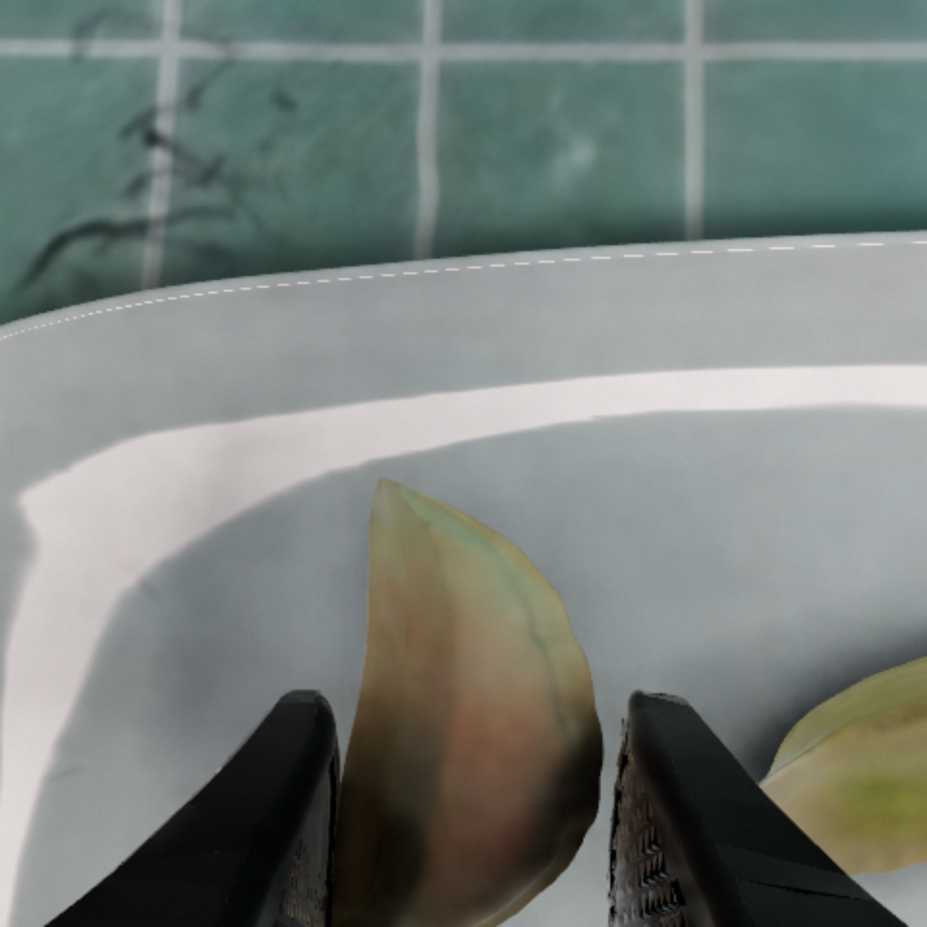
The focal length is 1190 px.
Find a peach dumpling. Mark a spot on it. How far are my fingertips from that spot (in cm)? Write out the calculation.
Where the fingertips would meet: at (469, 773), depth ~ 11.6 cm
Peach dumpling: at (472, 765), depth ~ 10.5 cm
Ahead = object depth - fingertip depth = 10.5 - 11.6 = -1.1 cm
Right of the fingertips ~ 0.1 cm
Down from the fingertips ~ -0.4 cm
Distance = sqrt(ahead**2 + right**2 + down**2) = sqrt((-1.1)**2 + 0.1**2 + (-0.4)**2) = 1.2 cm
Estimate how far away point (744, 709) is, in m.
0.155
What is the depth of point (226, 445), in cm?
15.8
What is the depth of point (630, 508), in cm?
16.0
